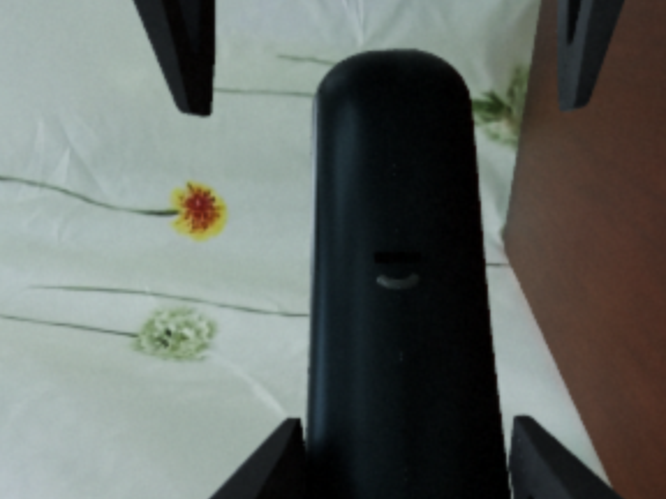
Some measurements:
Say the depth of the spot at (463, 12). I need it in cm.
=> 55.9 centimeters
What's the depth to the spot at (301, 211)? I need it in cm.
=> 61.5 centimeters
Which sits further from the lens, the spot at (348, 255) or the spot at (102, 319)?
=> the spot at (102, 319)
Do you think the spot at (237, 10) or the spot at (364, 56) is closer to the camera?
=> the spot at (364, 56)
